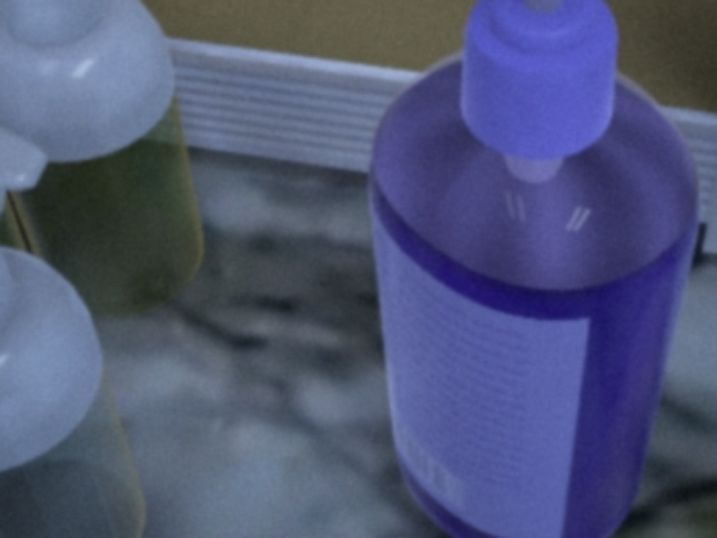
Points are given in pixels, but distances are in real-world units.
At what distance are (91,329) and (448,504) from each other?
103 millimetres

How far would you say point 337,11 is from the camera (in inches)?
17.90

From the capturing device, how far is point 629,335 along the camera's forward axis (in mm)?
304

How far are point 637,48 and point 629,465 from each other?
0.466 feet

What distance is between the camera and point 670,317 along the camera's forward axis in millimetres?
315

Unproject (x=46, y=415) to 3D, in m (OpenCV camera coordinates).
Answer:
(-0.070, 0.033, 0.325)

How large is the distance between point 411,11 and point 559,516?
0.175 meters

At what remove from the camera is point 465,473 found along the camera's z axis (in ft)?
1.159

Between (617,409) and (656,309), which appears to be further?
(617,409)

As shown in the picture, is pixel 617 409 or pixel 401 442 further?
pixel 401 442

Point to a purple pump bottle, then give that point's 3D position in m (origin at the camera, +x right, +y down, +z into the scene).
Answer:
(479,270), at (0.024, 0.000, 0.291)

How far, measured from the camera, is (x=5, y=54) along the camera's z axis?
0.380 meters

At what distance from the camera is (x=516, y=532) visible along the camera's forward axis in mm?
365

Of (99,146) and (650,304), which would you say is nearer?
(650,304)

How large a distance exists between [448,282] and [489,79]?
45mm

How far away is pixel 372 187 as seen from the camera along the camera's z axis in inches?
12.32

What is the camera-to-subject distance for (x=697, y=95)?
16.65 inches

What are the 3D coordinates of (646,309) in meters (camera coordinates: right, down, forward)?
(0.060, 0.008, 0.300)
